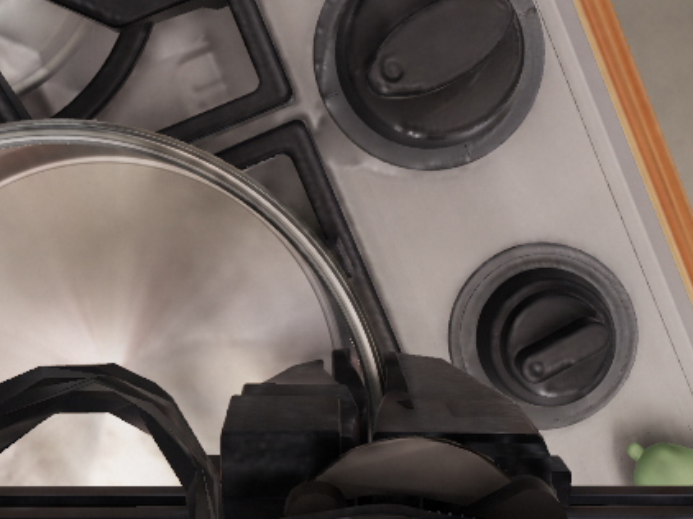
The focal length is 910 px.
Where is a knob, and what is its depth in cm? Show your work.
Pixel: (424, 78)
Opposite edges: (335, 53), (525, 53)
Span in pixels = 525 - 335 = 190 px
Real span ~ 4.6 cm
Depth = focal length * real span / span in pixels = 910 * 4.6 / 190 = 22.0 cm
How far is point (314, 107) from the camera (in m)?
0.234
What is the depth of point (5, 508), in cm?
10.6
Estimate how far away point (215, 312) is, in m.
0.165
